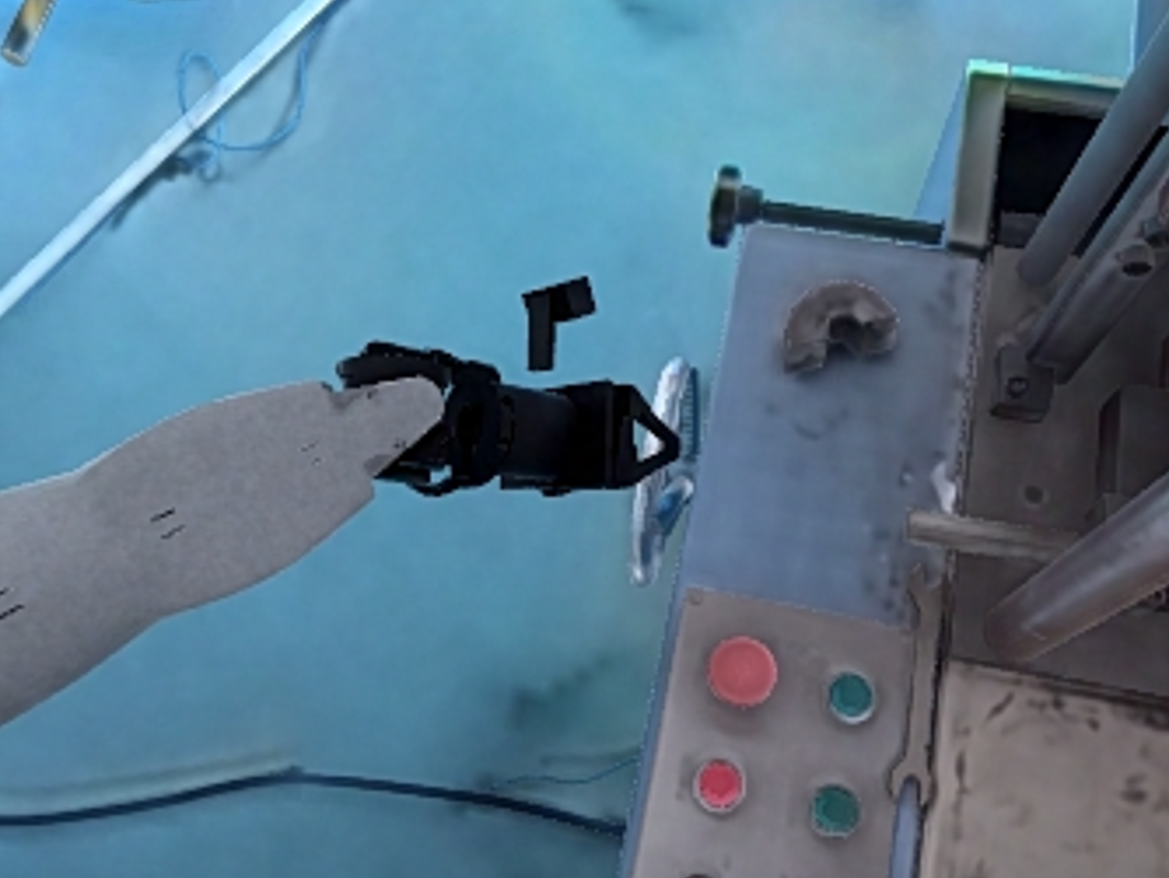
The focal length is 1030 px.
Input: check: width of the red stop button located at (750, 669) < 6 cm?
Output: Yes
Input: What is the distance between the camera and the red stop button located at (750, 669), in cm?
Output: 59.4 cm
